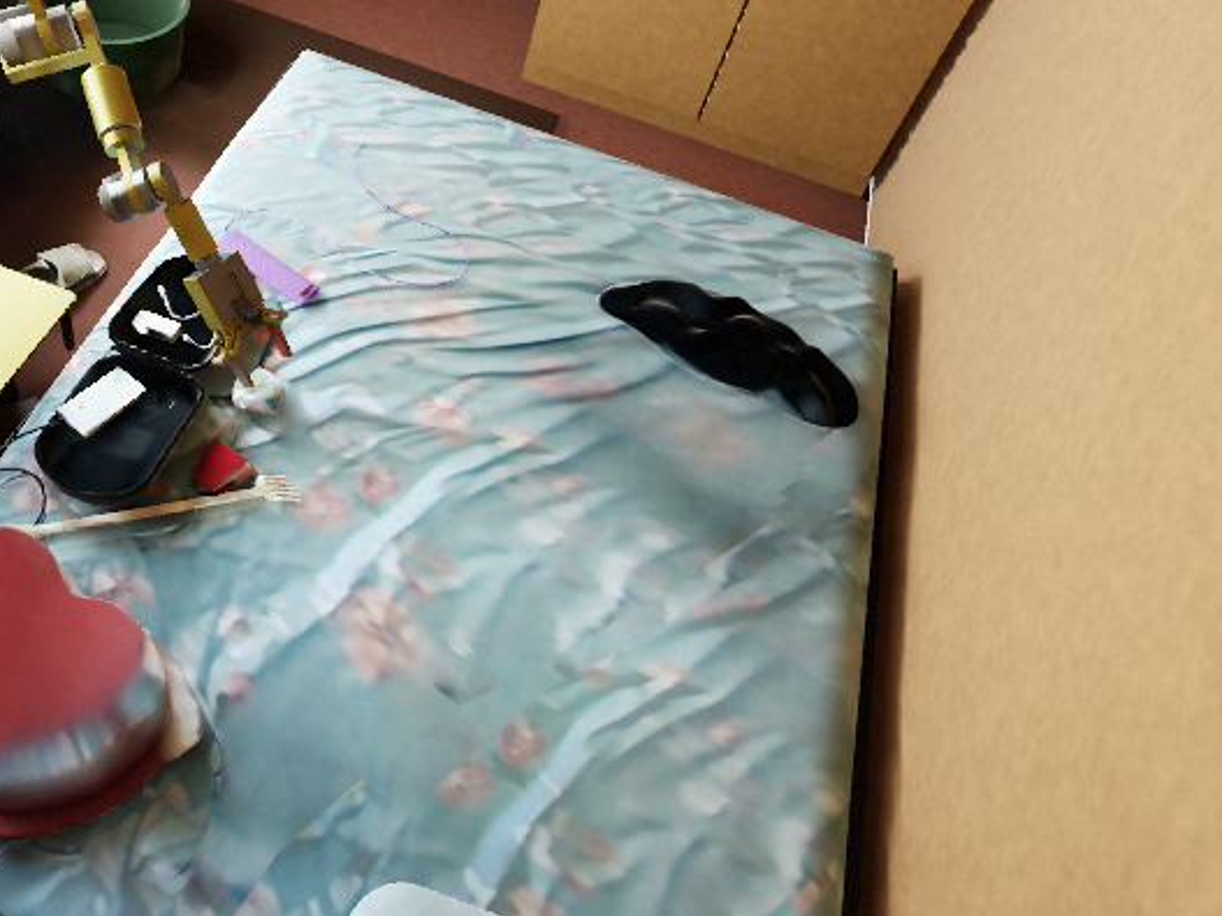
The longest visible dimension of the dark clothes at (764, 351) is 0.50 m.
